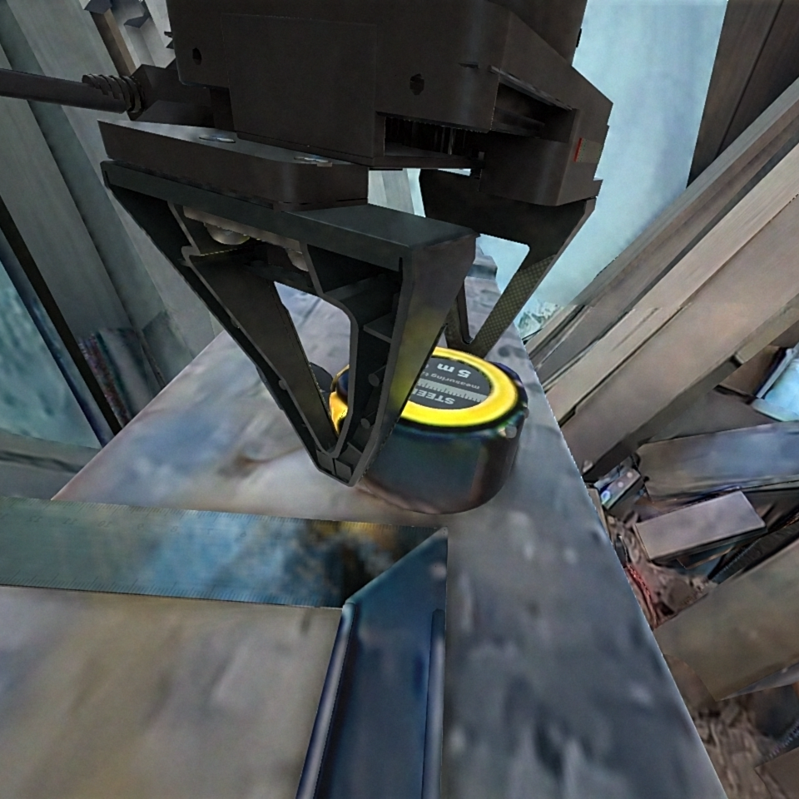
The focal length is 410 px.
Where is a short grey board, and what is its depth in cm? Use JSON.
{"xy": [776, 442], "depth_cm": 83.0}
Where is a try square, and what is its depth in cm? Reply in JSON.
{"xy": [370, 735], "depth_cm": 8.0}
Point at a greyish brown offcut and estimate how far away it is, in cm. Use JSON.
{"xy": [665, 546], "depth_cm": 86.4}
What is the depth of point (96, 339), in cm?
43.2
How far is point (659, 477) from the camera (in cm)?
93.8
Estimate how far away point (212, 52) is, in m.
0.069
